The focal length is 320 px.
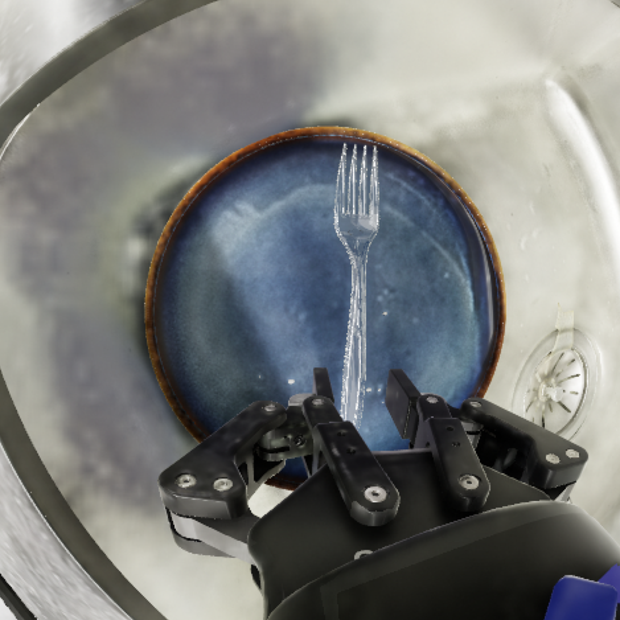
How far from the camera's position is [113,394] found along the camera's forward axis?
0.126 m

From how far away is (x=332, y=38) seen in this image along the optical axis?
103 millimetres

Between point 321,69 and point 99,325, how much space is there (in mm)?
165

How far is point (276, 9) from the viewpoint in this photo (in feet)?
0.256

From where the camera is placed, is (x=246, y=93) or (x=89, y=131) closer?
(x=89, y=131)

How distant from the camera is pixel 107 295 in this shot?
152 mm

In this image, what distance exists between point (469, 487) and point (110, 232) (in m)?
0.197

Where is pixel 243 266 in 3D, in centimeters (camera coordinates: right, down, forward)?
(-3.8, -2.5, 18.2)

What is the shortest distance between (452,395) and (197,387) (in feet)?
0.520

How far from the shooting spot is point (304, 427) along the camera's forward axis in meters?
0.115

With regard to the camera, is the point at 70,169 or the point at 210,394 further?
the point at 210,394

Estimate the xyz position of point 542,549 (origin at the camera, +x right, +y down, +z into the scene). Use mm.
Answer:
(30, 30, 25)

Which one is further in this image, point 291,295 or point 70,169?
point 291,295

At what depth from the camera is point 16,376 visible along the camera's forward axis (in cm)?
7.7

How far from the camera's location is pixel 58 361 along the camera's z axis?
0.329 ft

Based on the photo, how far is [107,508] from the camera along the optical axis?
89mm

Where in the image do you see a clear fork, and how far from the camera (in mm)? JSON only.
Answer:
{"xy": [362, 233], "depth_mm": 182}

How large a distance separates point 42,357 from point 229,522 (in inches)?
3.64

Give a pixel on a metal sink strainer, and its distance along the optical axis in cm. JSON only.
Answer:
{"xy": [559, 377], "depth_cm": 22.9}
